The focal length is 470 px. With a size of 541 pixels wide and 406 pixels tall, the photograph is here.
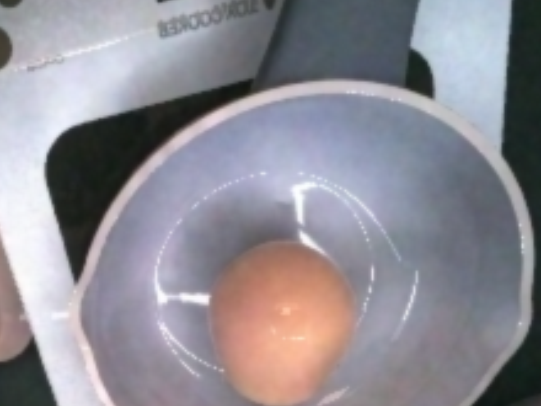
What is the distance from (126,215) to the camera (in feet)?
0.422

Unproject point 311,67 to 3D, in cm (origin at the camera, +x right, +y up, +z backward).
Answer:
(0.5, 2.9, -12.2)

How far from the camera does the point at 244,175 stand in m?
0.149

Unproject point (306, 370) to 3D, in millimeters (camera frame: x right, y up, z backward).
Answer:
(7, -43, -125)

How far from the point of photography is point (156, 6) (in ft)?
0.451

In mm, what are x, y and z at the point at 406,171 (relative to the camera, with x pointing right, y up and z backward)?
(32, 7, -157)

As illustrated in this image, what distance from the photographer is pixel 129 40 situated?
135 mm

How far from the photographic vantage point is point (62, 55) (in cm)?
12.9

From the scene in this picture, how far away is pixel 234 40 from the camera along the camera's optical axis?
0.145 m

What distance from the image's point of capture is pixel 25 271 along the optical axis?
0.136 meters

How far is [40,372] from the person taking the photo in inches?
7.01

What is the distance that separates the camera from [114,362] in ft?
0.438
